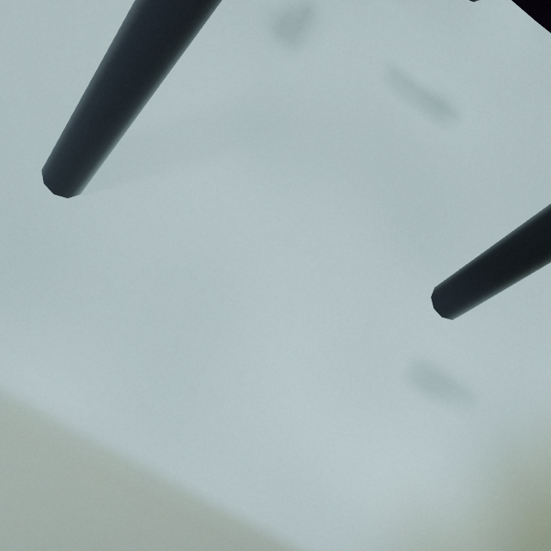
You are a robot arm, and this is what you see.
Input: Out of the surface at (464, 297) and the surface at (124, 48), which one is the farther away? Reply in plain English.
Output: Comparing the surface at (464, 297) with the surface at (124, 48), the object at greater depth is the surface at (464, 297).
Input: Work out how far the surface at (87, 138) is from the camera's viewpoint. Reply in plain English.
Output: From the viewpoint of this photo, the surface at (87, 138) is 38.0 in away.
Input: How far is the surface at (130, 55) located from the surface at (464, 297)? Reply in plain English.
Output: The straight-line distance between the surface at (130, 55) and the surface at (464, 297) is 18.7 in.
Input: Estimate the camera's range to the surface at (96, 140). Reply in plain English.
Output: Seen from the camera, the surface at (96, 140) lies at a depth of 37.9 in.
